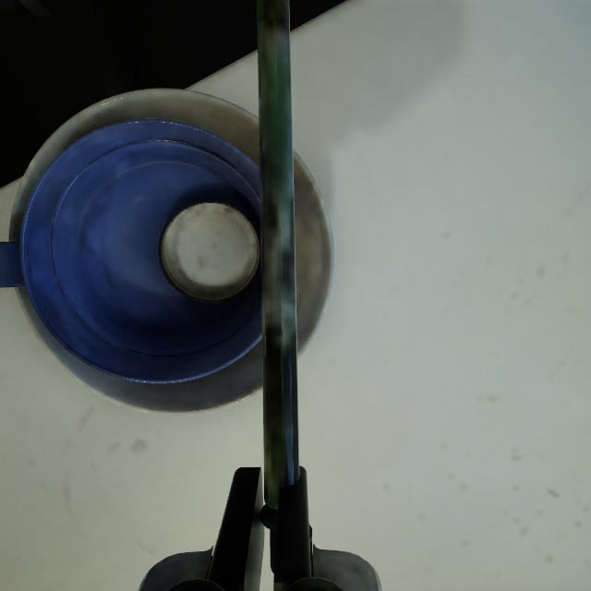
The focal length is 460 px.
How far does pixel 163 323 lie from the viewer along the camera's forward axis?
240 mm

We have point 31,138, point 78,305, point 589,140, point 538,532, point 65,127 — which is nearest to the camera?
point 65,127

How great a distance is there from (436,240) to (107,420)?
207 millimetres

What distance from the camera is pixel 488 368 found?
26.1cm

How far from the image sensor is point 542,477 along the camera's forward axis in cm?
27.1

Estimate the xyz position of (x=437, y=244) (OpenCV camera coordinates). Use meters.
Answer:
(0.077, -0.028, 0.252)

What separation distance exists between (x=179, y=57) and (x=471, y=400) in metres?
1.139

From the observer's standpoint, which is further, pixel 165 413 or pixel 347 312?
pixel 347 312

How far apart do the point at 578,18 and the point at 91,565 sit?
15.80 inches

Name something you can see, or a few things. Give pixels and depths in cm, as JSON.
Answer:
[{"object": "dark green pen", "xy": [275, 132], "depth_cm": 11.2}]

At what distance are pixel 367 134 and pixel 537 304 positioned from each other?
0.435ft

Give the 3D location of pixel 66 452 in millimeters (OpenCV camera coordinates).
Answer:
(-128, 88, 260)

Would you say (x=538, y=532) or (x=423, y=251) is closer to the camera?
(x=423, y=251)

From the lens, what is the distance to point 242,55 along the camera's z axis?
1131mm

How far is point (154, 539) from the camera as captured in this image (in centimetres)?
26.8

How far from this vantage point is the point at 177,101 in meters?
0.194

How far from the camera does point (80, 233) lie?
0.225 metres

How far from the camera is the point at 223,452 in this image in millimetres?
263
